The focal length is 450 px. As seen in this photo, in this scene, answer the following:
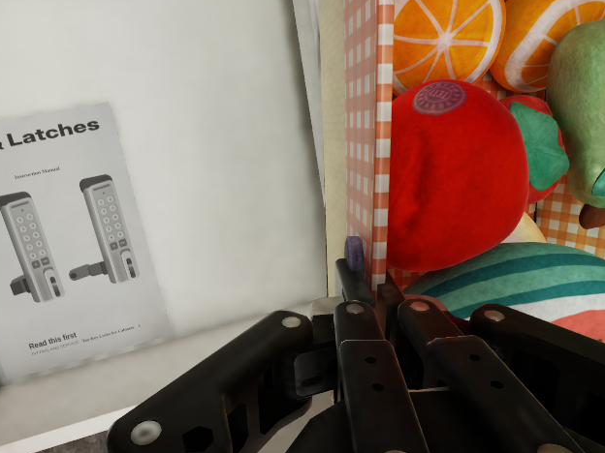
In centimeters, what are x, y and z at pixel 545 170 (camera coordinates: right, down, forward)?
(11.0, -2.5, 21.2)

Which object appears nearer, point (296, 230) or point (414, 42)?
point (414, 42)

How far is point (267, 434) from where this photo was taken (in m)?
0.112

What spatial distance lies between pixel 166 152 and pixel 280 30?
14.4 centimetres

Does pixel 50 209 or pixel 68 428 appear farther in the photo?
pixel 50 209

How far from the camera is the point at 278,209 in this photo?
0.427 metres

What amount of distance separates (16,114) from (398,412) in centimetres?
37.9

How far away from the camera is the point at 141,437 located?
0.081 metres

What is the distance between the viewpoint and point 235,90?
15.47 inches

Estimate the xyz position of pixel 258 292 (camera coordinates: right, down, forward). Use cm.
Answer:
(-4.3, 6.5, 43.9)

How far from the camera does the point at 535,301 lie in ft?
0.593

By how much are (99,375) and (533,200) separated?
35.5 centimetres

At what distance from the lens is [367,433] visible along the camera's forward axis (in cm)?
7.7

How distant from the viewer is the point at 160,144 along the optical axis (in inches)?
15.11

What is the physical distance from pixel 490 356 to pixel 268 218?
338 millimetres

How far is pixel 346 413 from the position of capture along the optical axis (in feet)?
0.302

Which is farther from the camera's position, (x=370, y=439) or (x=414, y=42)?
(x=414, y=42)
